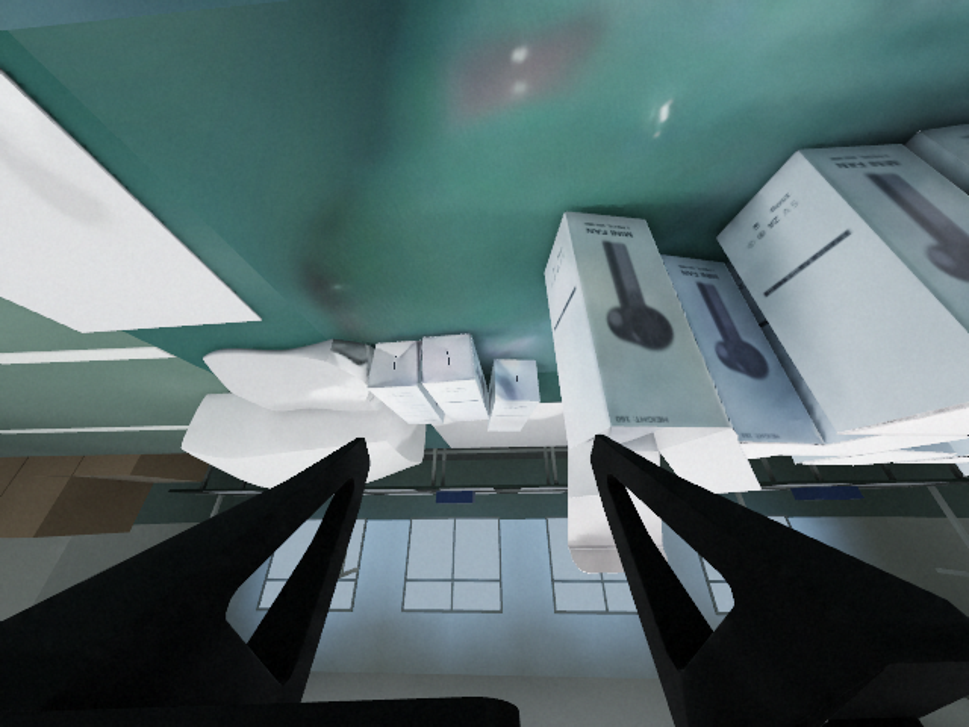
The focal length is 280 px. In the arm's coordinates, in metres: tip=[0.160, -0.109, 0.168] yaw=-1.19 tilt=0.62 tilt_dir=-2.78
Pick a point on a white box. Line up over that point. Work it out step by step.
White box: pixel (901, 340)
Going straight down, the gripper lands at: (480, 169)
Offset right in the image ≈ 0.213 m
Offset up in the image ≈ -0.003 m
Image right, in the arm's axes = (cos(yaw), sin(yaw)) = (cos(-1.19), sin(-1.19)) = (0.372, -0.928)
Image up, in the arm's axes = (-sin(yaw), cos(yaw)) = (0.928, 0.372)
Move = offset right · image right + offset up · image up = 0.213 · (0.372, -0.928) + (-0.003) · (0.928, 0.372) = (0.076, -0.199) m
Target = tip + move = (0.160, -0.109) + (0.076, -0.199) = (0.236, -0.308) m
Length of the move = √(0.076² + (-0.199)²) = 0.213 m
Lined up before moving (within 0.02 m)? 0.213 ≥ 0.02, so no
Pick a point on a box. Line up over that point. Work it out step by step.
Box: pixel (450, 364)
Going straight down, the gripper lands at: (480, 169)
Offset right in the image ≈ -0.040 m
Offset up in the image ≈ -0.216 m
Image right, in the arm's axes = (cos(yaw), sin(yaw)) = (cos(-1.19), sin(-1.19)) = (0.372, -0.928)
Image up, in the arm's axes = (-sin(yaw), cos(yaw)) = (0.928, 0.372)
Move = offset right · image right + offset up · image up = -0.040 · (0.372, -0.928) + (-0.216) · (0.928, 0.372) = (-0.215, -0.043) m
Target = tip + move = (0.160, -0.109) + (-0.215, -0.043) = (-0.055, -0.152) m
Length of the move = √((-0.215)² + (-0.043)²) = 0.219 m
Lined up before moving (within 0.02 m)? 0.219 ≥ 0.02, so no
